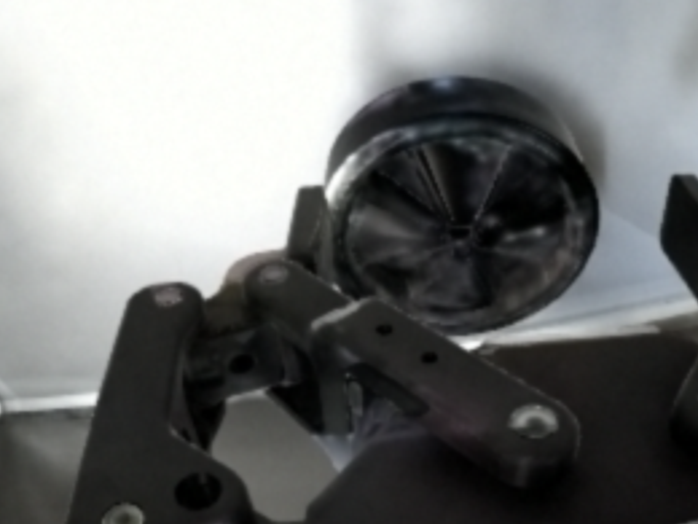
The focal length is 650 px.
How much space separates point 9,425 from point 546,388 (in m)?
0.317

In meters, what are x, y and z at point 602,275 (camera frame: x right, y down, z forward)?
(0.102, 0.006, 0.247)

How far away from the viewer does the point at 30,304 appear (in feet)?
0.851

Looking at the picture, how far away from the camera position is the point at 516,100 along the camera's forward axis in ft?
0.585

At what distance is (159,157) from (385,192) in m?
0.075

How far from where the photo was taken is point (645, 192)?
0.214m

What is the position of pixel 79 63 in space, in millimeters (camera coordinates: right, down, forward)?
(-83, -59, 179)

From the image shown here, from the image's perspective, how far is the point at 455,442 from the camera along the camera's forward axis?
0.254ft

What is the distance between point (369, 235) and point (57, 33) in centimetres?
11.4

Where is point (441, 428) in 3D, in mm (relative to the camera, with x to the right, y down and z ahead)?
(11, 21, 79)

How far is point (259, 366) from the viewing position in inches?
4.57

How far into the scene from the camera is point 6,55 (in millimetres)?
176

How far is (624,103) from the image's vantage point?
0.612 feet

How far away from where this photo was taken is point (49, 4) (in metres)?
0.164

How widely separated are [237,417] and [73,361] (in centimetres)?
8.3

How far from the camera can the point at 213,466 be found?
0.253 ft

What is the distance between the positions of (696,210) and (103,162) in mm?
179
